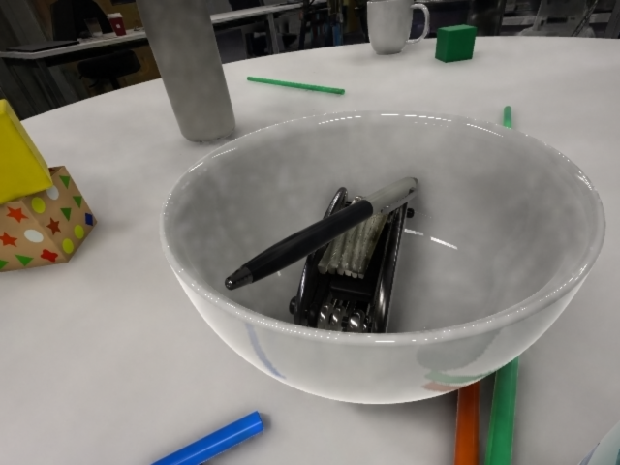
**What's the camera's distance to the blue stick located at column 230, row 435? (Unit: m)**
0.130

**Tell me how far it is between the pen located at column 336, row 228 and the spot at pixel column 440, row 44. (Unit: m)**
0.633

**Depth to the metal bottle located at column 171, row 44, please. (Unit: m)**
0.342

**Can you tell how far the pen located at column 336, row 228 is from the camera? (Unit: m)**
0.125

**How far would I have to move to get from the green stick located at column 324, row 88 to the blue stick located at column 230, row 435 in a straight line? (Unit: m)**
0.506

**Camera distance of the white mug located at column 390, row 40? (Unit: m)**
0.686

**Tell me if the spot at pixel column 440, row 44 is farther away than the spot at pixel column 382, row 298.**
Yes.

